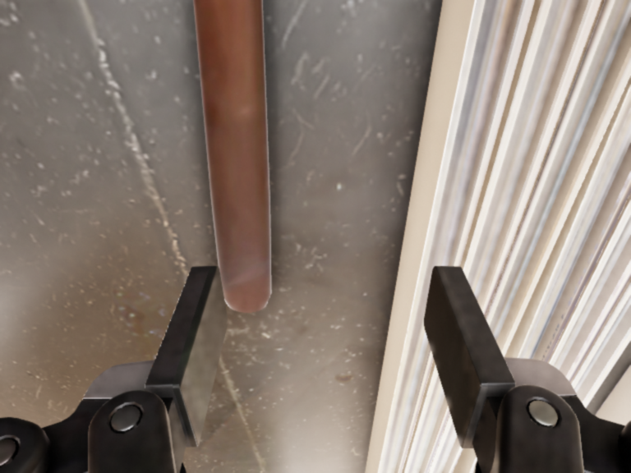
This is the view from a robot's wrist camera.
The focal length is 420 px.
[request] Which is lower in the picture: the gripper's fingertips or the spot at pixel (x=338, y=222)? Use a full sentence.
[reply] The gripper's fingertips are lower in the picture.
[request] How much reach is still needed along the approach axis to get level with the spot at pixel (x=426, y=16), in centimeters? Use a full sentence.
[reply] Along where the gripper points, the separation between its tips and the spot at pixel (x=426, y=16) is 11.6 centimeters.
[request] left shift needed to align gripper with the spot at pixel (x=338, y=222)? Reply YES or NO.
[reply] NO
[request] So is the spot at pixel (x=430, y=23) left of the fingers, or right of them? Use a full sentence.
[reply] With respect to the fingers, the spot at pixel (x=430, y=23) is located on the right.
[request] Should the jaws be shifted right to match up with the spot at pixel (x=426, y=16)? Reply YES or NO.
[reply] YES
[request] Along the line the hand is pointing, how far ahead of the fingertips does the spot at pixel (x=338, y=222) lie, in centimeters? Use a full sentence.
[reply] In the pointing direction, the distance still to close between the jaws and the spot at pixel (x=338, y=222) is 12.2 centimeters.
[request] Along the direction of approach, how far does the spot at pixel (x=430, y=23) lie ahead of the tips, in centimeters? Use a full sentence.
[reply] Ignoring sideways offset, the spot at pixel (x=430, y=23) is ahead of the fingertips along the gripper's axis by 11.6 centimeters.
